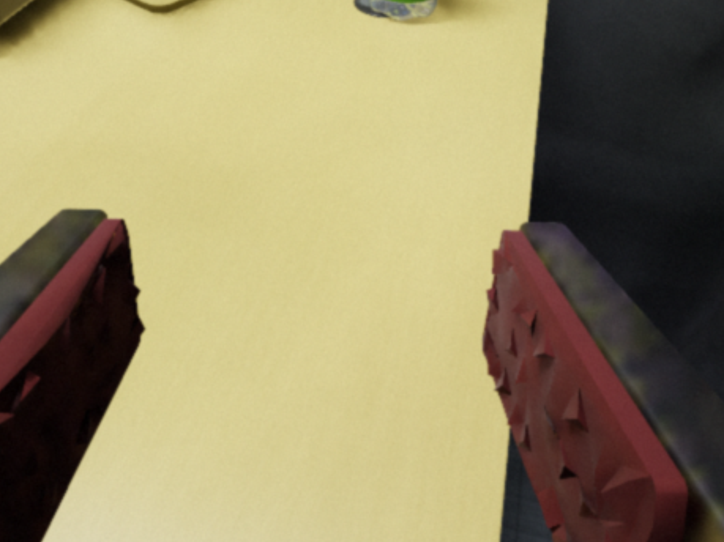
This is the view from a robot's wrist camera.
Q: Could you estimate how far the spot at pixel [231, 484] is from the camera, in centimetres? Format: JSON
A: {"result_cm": 27.9}
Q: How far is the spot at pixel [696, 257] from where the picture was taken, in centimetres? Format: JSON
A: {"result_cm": 112.6}
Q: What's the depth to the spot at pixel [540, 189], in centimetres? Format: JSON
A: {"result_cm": 109.2}
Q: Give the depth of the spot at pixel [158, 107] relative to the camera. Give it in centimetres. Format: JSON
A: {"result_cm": 47.5}
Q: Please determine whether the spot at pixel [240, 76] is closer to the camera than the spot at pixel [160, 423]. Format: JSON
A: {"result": false}
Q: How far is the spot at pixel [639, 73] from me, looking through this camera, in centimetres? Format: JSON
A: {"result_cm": 87.8}
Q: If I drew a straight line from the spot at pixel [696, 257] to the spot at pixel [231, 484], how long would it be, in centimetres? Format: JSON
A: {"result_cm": 107.3}
